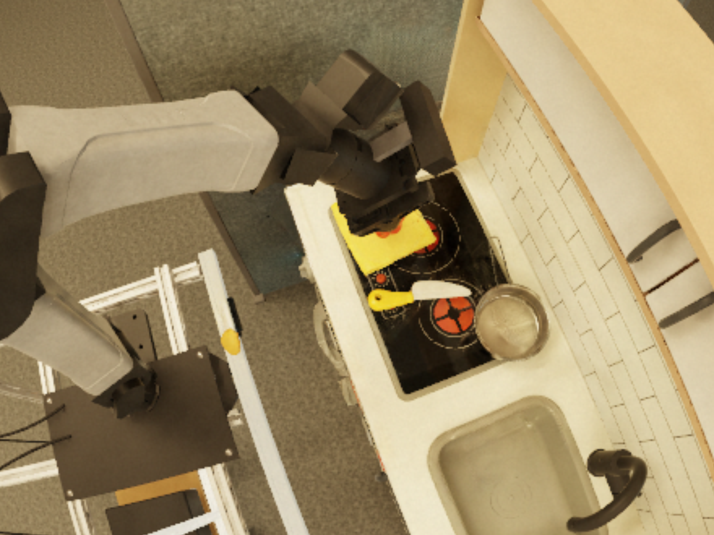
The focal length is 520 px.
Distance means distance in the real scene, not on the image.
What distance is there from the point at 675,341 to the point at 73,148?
408 mm

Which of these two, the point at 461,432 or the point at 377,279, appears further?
the point at 377,279

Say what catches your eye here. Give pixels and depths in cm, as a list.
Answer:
- knife [385, 303]: 64.4 cm
- silver pot [528, 321]: 64.7 cm

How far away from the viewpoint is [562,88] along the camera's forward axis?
0.370 meters

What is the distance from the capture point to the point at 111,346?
0.427 m

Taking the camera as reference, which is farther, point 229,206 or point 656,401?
point 229,206

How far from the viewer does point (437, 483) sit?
0.581m

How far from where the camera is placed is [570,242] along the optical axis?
0.561 metres

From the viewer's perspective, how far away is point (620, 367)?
530 mm

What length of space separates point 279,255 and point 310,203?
1.686 feet

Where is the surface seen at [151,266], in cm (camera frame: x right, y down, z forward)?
(-57.8, 0.2, 140.4)

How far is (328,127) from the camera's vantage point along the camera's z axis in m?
0.426

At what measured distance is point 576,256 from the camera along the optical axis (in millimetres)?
557

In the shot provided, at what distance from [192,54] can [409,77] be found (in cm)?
35.9

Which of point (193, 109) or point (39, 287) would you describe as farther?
point (193, 109)

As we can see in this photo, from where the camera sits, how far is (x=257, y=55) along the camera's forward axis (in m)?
0.667

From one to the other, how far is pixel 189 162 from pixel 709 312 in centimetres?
35.2

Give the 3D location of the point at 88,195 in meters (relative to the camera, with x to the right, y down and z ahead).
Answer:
(-0.153, -0.039, 0.270)
